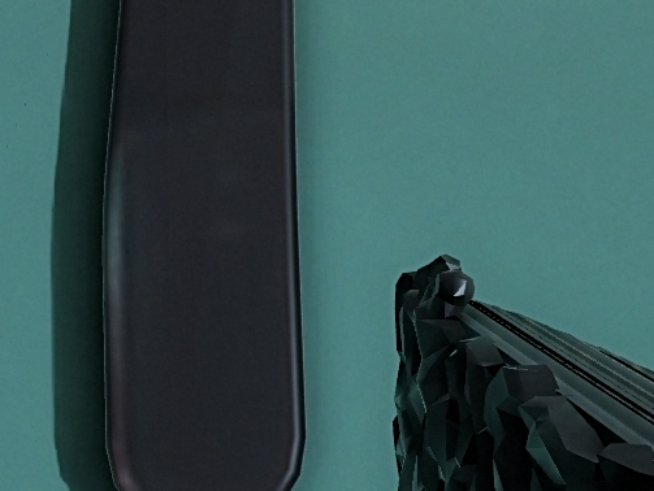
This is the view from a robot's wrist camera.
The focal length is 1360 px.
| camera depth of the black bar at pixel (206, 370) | 0.126 meters |
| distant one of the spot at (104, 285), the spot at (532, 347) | the spot at (104, 285) |
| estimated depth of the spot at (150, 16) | 0.133 meters |
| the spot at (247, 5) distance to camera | 0.133 meters |
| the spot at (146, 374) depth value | 0.126 meters |
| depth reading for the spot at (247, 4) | 0.134 meters |
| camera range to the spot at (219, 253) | 0.128 meters |
